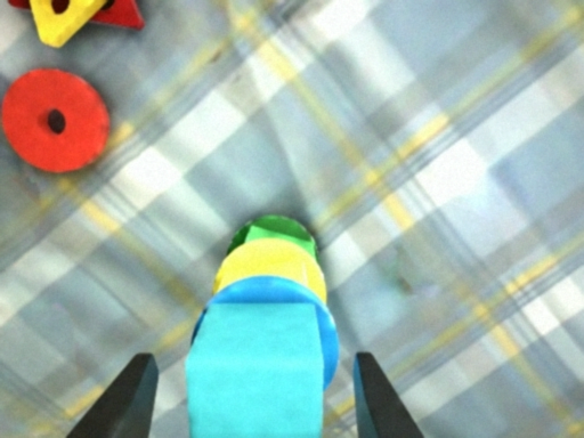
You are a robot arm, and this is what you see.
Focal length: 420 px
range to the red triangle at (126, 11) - 17.2cm
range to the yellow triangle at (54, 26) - 16.6cm
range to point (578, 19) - 18.1cm
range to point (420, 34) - 18.2cm
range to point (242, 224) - 20.1cm
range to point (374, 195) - 19.8cm
